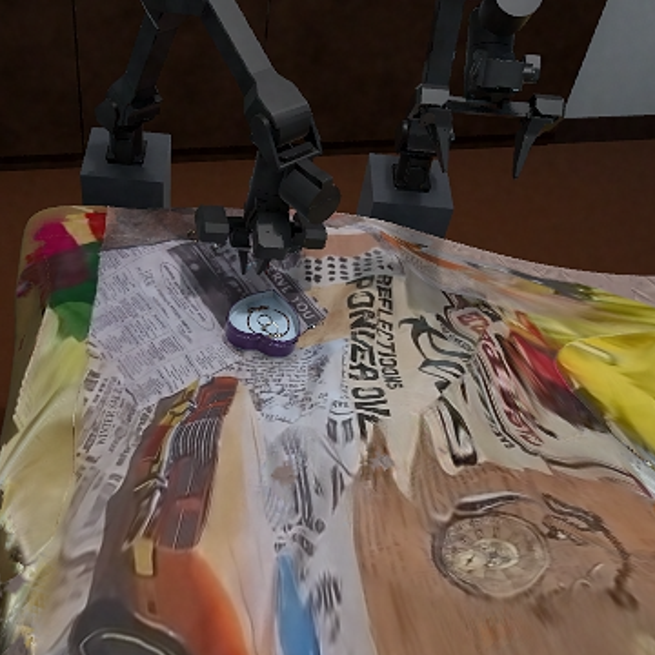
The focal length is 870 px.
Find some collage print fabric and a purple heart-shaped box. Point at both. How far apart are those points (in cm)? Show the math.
Collage print fabric: at (621, 393), depth ~ 134.1 cm
Purple heart-shaped box: at (266, 346), depth ~ 123.4 cm
Offset in the image plane ~ 55.1 cm
Depth offset = 134.1 - 123.4 = 10.7 cm
Distance = sqrt(offset in the image plane**2 + depth offset**2) = sqrt(55.1**2 + 10.7**2) = 56.1 cm
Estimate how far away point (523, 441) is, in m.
1.201
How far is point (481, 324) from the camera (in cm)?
130.9
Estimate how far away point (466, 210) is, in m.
2.517
